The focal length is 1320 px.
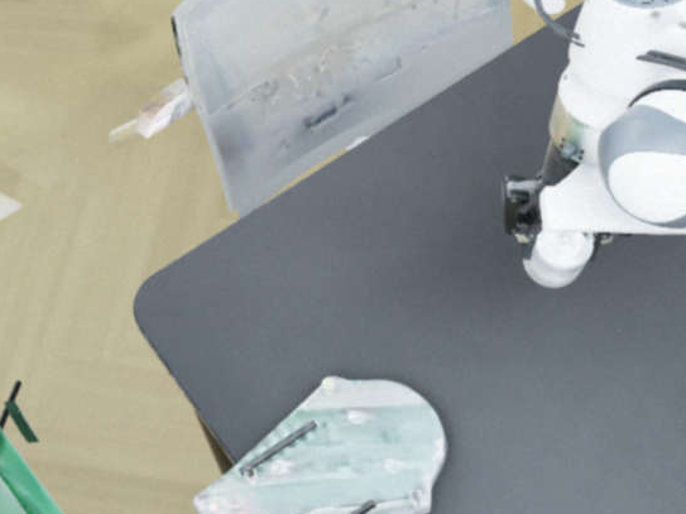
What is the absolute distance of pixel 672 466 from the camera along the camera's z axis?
56.63 inches

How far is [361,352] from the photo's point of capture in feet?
5.008

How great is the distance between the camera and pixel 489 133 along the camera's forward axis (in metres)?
1.663

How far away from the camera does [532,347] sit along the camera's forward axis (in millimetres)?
1516

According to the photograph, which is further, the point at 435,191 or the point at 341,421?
the point at 435,191

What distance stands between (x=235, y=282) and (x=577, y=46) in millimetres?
619

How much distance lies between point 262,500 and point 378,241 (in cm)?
35.5

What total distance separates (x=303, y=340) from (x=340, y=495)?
0.202m

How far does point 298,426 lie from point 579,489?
308 millimetres

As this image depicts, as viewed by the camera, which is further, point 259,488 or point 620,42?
point 259,488

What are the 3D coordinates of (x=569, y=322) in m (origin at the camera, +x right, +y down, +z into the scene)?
(0.257, 0.075, 1.529)

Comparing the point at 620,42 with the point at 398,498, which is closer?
the point at 620,42

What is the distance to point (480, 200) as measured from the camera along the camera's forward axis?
161.6cm

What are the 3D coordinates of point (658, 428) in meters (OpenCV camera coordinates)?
(0.341, 0.186, 1.460)

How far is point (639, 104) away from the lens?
103.2 centimetres

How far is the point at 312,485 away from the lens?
56.28 inches

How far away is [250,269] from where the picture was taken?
62.59 inches

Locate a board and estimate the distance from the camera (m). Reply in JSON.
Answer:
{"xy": [374, 428], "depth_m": 1.457}
